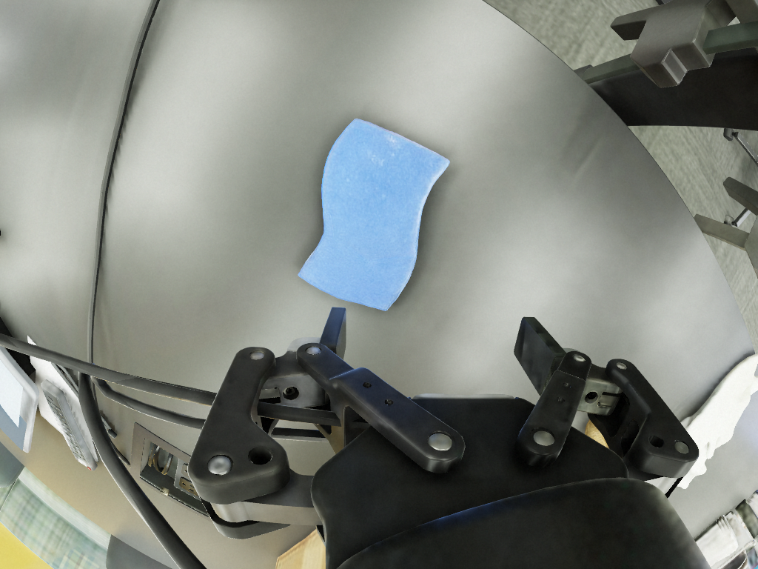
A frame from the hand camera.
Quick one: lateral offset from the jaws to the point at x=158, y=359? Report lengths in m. left: 0.245
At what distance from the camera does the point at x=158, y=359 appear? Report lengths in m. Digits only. 0.276
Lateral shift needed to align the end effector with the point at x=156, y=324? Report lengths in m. left: 0.232
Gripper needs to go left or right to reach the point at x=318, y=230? left
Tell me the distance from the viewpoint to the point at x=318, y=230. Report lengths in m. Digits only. 0.229
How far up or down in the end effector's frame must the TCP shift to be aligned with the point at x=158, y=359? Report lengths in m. down: 0.088
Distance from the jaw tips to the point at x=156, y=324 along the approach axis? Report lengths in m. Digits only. 0.075
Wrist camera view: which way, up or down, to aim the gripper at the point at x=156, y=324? down
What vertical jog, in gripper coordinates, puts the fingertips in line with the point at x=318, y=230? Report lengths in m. up: 0.032
